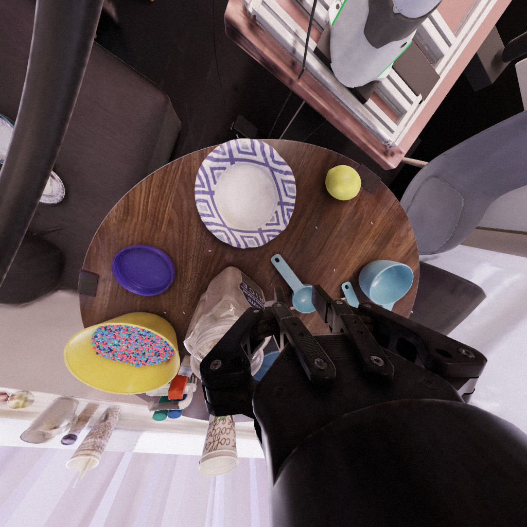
Relative move from jaws to the yellow bowl at (80,357), in inches? Use a full sentence.

In gripper coordinates, the offset from the fingertips to the yellow bowl at (80,357) is 13.9 inches to the left, 6.1 inches down and 2.9 inches forward.

The large teal measuring cup at (397,276): left or right of the hand? Use a full sentence.

Aligning the TCP with the large teal measuring cup at (397,276) requires a shift to the right.

Determine whether the gripper is lined up with pixel (309,225) to a tolerance of 2 inches.

No

Along the tool's pointing axis, how far past the tip is the large teal measuring cup at (397,276), in inches? Use a full sentence.

Along where the gripper points, the separation between its tips and the large teal measuring cup at (397,276) is 6.2 inches.

How far is pixel (155,390) displaced sideways from the gripper fingers, in inches? Use a full sentence.

The horizontal offset in the image from the tool tip to pixel (155,390) is 11.1 inches to the left.

Estimate the distance between the fingertips and pixel (136,216). Give it in inches. Use a full sentence.

From the fingertips, the distance to pixel (136,216) comes to 10.8 inches.

